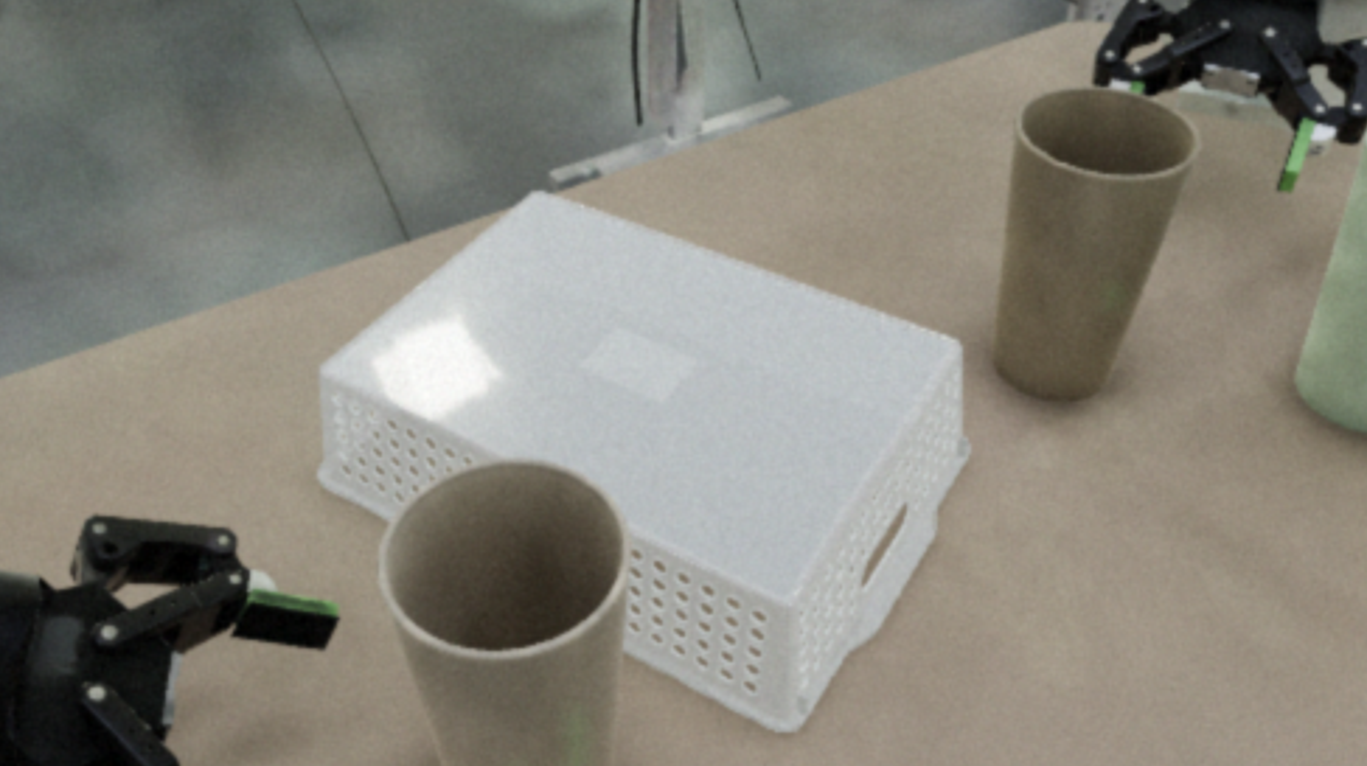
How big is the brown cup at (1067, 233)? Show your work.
Actual span: about 17.1 cm
Edges: (1007, 383), (1125, 90)
Span in pixels = sqrt((1125 - 1007)^2 + (383 - 90)^2) = 316 px
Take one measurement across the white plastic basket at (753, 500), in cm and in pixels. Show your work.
Actual span: about 29.6 cm
Edges: (408, 294), (917, 564)
Span in pixels = sqrt((917 - 408)^2 + (564 - 294)^2) = 576 px
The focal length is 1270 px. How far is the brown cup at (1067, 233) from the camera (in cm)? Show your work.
Distance from the camera = focal length * actual span / span in pixels = 1270 * 17.1 / 316 = 68.7 cm
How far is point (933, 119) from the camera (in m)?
0.951
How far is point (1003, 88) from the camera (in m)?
0.982
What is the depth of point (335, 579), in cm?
63.3
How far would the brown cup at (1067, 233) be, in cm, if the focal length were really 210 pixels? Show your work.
Distance from the camera = focal length * actual span / span in pixels = 210 * 17.1 / 316 = 11.4 cm
